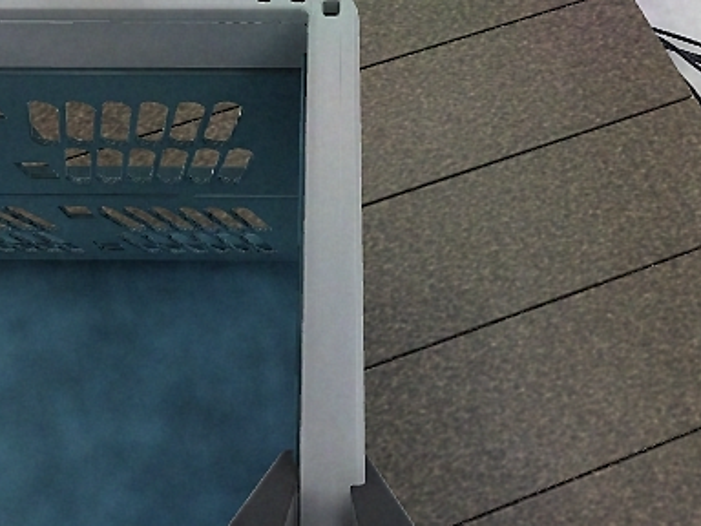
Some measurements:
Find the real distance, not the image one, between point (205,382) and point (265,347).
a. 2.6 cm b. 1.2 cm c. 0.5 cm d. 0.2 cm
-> a
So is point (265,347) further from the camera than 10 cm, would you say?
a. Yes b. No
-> a
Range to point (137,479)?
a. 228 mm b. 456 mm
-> a
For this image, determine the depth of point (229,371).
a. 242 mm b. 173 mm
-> a
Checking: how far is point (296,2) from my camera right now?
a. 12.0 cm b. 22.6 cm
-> a
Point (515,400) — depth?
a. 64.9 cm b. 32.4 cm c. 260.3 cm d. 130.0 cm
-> b
